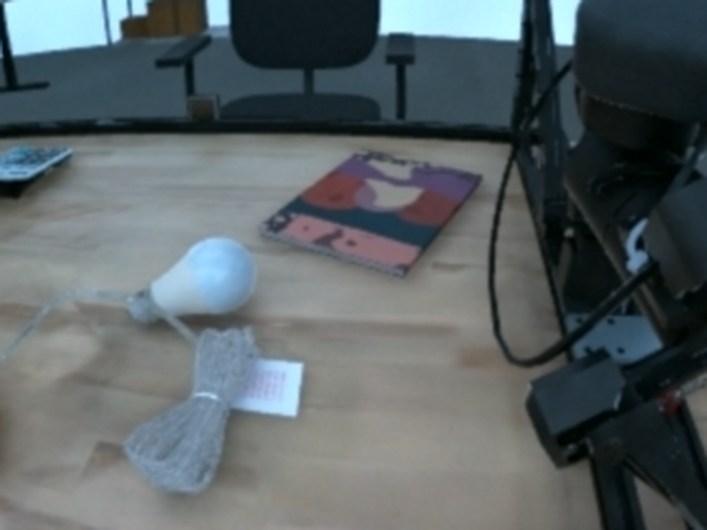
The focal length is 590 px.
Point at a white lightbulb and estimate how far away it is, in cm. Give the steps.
Pixel: (225, 262)
Endpoints: (181, 261), (223, 313)
Span in the image = √((223 − 181)² + (313 − 261)²) = 67 px
Physical span ≈ 5.1 cm
Depth = focal length × physical span ÷ span in the image = 590 × 5.1 ÷ 67 = 44.9 cm
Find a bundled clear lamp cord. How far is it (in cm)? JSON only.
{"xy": [205, 421], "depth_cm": 31.9}
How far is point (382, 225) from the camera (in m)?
0.562
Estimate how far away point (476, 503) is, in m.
0.322
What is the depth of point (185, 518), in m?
0.303
